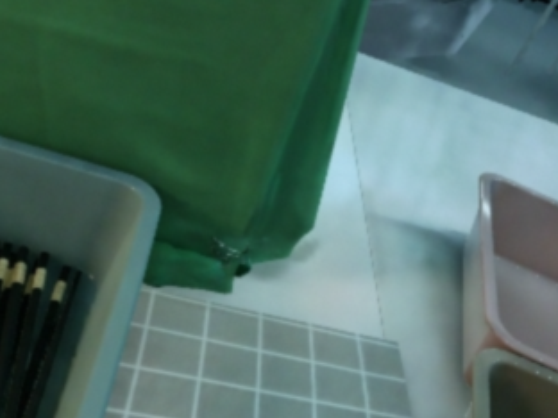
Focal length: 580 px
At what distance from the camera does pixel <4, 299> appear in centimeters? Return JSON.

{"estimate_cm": 43.1}

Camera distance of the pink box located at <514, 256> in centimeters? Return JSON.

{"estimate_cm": 71.8}

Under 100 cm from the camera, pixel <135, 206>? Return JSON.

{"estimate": true}

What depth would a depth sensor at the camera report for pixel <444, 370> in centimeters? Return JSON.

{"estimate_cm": 54.2}

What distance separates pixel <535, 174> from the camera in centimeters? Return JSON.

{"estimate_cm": 98.2}

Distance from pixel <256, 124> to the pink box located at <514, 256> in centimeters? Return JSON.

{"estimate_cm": 44.0}

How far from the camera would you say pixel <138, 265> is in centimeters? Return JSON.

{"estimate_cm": 39.0}

